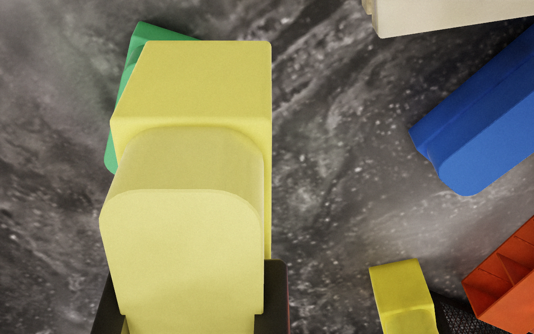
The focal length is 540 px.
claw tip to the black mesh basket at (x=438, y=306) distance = 26.3cm
